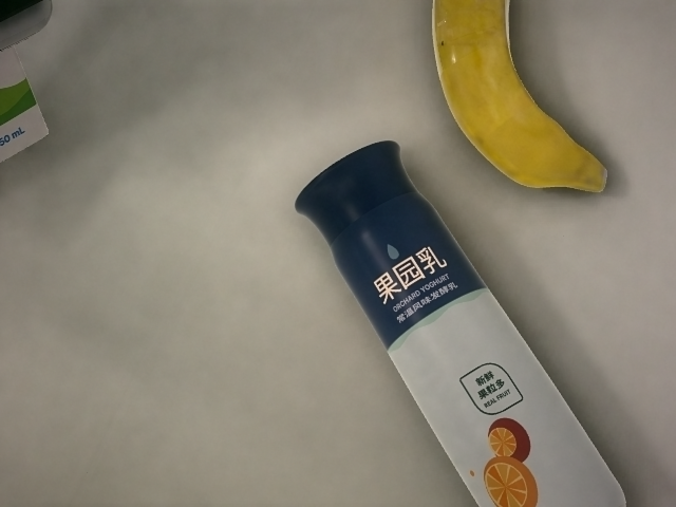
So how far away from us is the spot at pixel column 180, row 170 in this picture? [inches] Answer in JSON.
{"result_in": 27.2}
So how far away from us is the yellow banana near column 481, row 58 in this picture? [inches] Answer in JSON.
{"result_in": 25.4}
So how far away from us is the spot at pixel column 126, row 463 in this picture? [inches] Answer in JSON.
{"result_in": 26.4}
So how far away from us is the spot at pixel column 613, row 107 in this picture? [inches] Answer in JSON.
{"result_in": 26.3}
